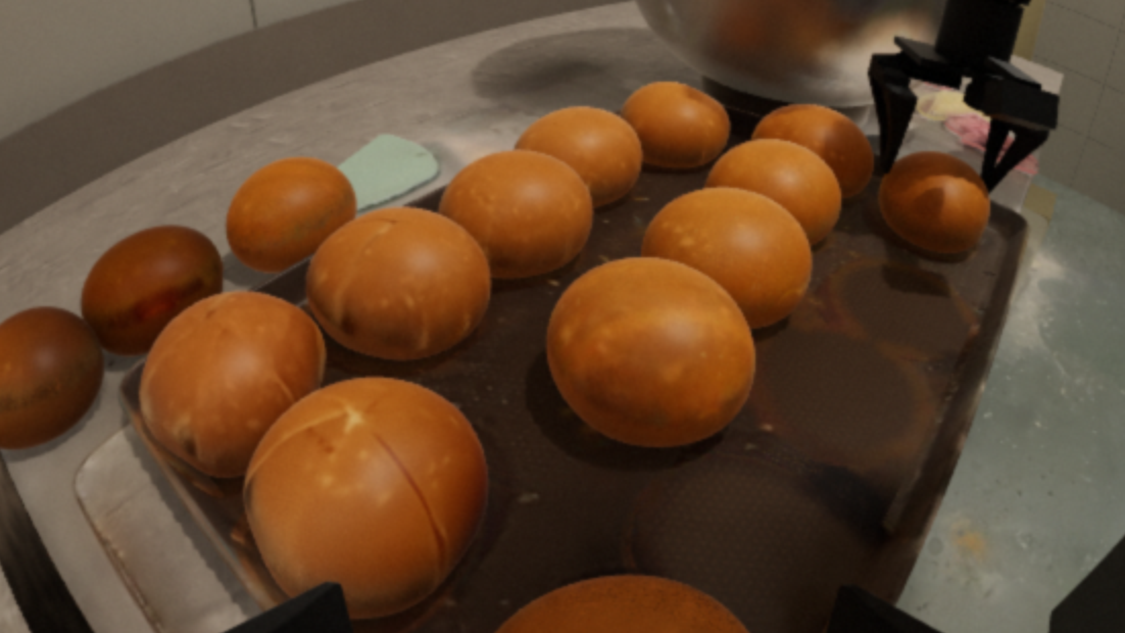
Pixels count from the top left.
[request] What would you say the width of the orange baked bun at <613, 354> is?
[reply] 9 centimeters
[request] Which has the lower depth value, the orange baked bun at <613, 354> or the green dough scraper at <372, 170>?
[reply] the orange baked bun
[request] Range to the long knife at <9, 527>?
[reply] 23 centimeters
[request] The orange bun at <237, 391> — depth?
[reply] 25 centimeters
